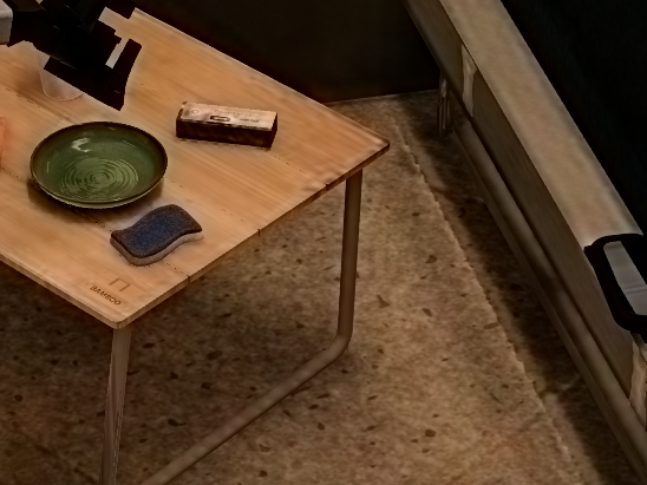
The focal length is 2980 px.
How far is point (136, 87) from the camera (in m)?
4.62
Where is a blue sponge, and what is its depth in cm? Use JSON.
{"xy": [174, 228], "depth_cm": 428.1}
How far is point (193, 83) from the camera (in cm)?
462.3
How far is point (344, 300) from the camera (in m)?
4.68
